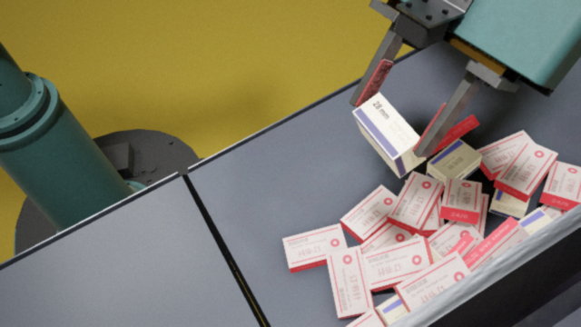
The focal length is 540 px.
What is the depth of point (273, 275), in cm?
60.0
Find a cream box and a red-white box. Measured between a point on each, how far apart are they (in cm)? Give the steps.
Cream box: at (382, 129), depth ≈ 39.0 cm
Red-white box: at (418, 189), depth ≈ 60.4 cm
Difference in the image plane ≈ 9.4 cm
Depth difference = 60.4 - 39.0 = 21.4 cm
Straight-line distance = sqrt(difference in the image plane^2 + depth difference^2) = sqrt(9.4^2 + 21.4^2) = 23.4 cm
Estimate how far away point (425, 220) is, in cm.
58.4
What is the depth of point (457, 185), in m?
0.590
